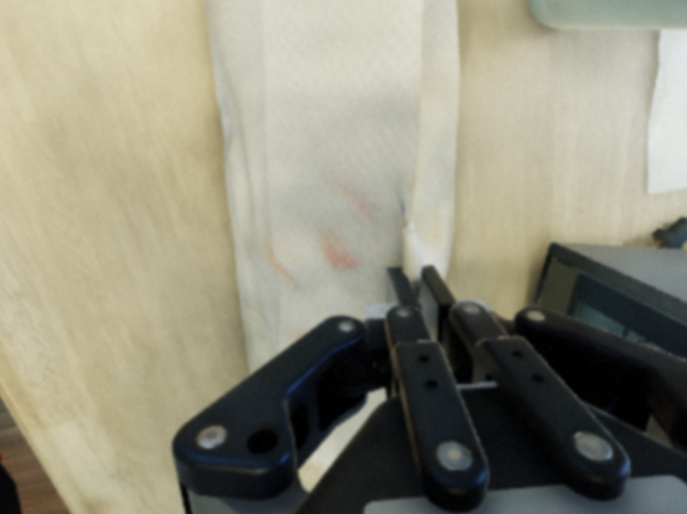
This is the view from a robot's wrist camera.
How far does the black power cord @ x=675, y=238 sit from the spot at pixel x=660, y=149 in centimeters? Number only. 7.5
Depth reading at the spot at pixel x=206, y=209 in centimeters? Number only. 26.5
Need to know the nearer one: the black power cord @ x=675, y=238 or the spot at pixel x=548, y=48. spot at pixel x=548, y=48
I'd like the distance from the camera to the spot at pixel x=55, y=467. Measure in centimeters. Number only. 31.7
What's the z-distance of the spot at pixel x=127, y=500 from the camera in centimeters? Number only. 34.0
